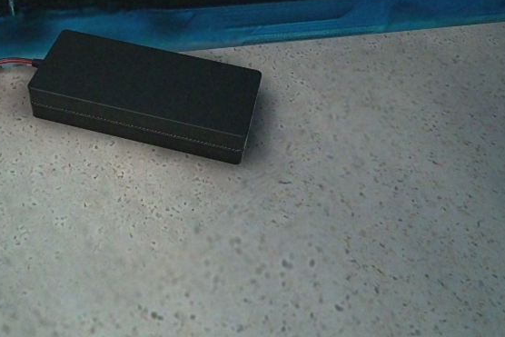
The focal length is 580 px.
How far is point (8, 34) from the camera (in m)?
0.484
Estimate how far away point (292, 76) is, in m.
0.429
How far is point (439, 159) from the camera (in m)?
0.384
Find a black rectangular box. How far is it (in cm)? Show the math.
Position in the image: (221, 102)
Edge pixels: (37, 69), (251, 118)
Size in pixels = √((251 − 37)² + (118 − 69)²) = 220 px
True size ≈ 14.2 cm
Distance from the camera = focal length × true size ÷ size in pixels = 580 × 14.2 ÷ 220 = 37.4 cm
